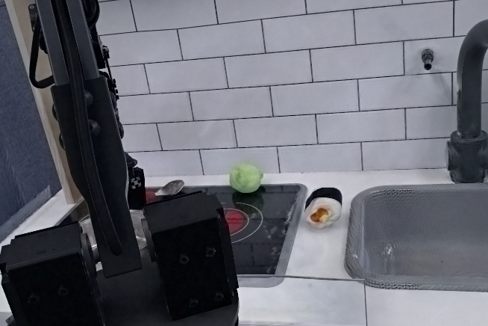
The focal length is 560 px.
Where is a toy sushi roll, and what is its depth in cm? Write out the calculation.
Location: (320, 206)
Edge pixels: (323, 186), (323, 228)
Size in the image = 228 − 186 = 42 px
Actual size ≈ 4.2 cm
Distance from the camera = focal length × actual size ÷ size in the image = 560 × 4.2 ÷ 42 = 56.0 cm
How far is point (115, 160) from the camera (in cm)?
24.7
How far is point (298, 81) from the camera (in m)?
0.634
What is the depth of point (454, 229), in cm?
59.9
